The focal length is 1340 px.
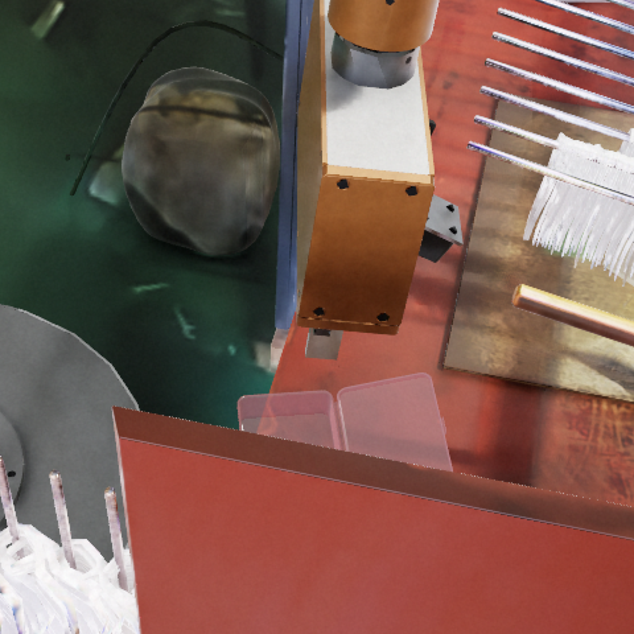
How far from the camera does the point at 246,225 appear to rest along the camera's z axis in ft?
6.957

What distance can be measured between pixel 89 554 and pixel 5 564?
1.61 inches

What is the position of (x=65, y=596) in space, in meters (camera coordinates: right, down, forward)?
(-0.120, 0.133, 0.639)

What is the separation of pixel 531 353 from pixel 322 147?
1.287 feet

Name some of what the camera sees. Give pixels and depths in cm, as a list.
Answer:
- flat rectangular board [625, 357]: 87.5 cm

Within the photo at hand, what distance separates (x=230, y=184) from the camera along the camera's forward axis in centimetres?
205.0

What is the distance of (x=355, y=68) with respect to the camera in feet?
1.793

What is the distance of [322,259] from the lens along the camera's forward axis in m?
0.537

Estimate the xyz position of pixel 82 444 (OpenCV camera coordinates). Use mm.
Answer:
(-257, 140, 1473)

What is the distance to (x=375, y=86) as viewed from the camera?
0.551 metres

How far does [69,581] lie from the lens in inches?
25.44

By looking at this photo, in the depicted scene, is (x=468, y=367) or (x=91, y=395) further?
(x=91, y=395)

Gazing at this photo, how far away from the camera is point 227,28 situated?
1.840 m

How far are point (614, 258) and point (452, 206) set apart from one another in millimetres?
219

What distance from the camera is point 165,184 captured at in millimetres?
2074

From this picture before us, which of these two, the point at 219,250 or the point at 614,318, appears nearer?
the point at 614,318

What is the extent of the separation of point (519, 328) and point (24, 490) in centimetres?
72.0

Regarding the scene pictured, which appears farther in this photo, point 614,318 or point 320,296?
point 614,318
